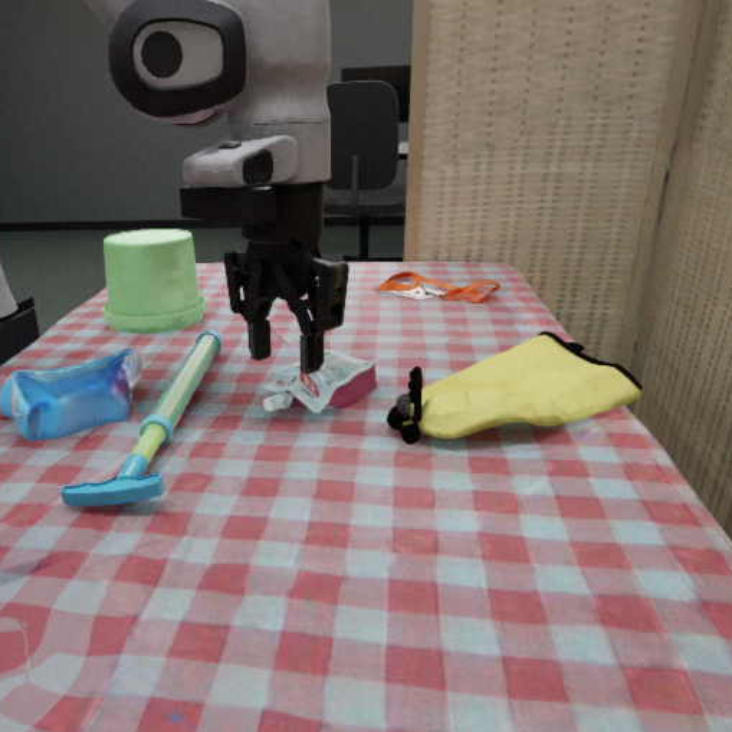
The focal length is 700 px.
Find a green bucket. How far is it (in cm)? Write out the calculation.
Location: (151, 265)
Edge pixels: (106, 281), (198, 281)
Size in the image = 198 - 106 = 92 px
Physical size ≈ 12.8 cm
Distance from the camera = focal length · physical size / size in the image = 700 · 12.8 / 92 = 97.4 cm
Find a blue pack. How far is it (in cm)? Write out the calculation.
Location: (62, 393)
Edge pixels: (1, 411), (136, 385)
Size in the image = √((136 - 1)² + (411 - 385)²) = 137 px
Physical size ≈ 14.5 cm
Distance from the camera = focal length · physical size / size in the image = 700 · 14.5 / 137 = 74.1 cm
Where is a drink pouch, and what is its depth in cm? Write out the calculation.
Location: (332, 386)
Edge pixels: (266, 389), (375, 372)
Size in the image = √((375 - 266)² + (389 - 372)²) = 110 px
Physical size ≈ 11.7 cm
Distance from the camera = focal length · physical size / size in the image = 700 · 11.7 / 110 = 74.5 cm
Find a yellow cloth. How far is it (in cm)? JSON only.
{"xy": [563, 376], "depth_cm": 71.5}
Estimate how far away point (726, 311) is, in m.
1.053
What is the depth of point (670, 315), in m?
1.230
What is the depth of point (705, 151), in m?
1.123
